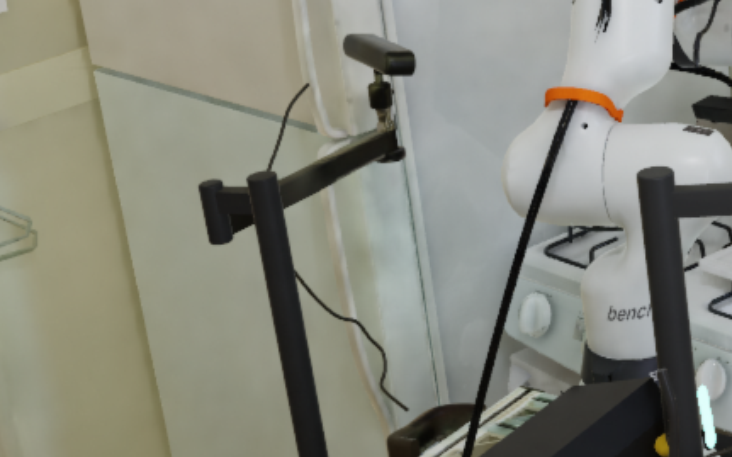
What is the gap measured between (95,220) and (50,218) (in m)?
0.086

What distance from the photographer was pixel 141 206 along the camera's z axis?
3.086 meters

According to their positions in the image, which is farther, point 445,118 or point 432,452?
point 445,118

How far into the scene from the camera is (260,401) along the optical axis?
2.963 meters

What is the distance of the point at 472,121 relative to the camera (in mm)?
2628

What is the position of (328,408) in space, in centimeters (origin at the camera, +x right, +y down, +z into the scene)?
(-5.5, 26.7, 279.0)

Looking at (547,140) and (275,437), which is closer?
(547,140)

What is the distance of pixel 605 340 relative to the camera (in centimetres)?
203.3

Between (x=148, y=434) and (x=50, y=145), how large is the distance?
0.569 meters

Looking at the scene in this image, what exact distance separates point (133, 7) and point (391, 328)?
0.680 metres

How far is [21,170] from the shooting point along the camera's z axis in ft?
10.200

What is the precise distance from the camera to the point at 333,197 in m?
2.512

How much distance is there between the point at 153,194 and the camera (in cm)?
303.6

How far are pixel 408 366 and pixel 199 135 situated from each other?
50.4cm

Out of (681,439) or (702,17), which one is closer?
(681,439)

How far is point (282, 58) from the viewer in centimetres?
257.7

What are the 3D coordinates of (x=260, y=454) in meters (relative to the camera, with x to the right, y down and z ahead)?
(-0.169, 0.363, 3.023)

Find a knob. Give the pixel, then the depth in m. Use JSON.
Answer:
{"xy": [529, 315], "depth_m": 2.588}
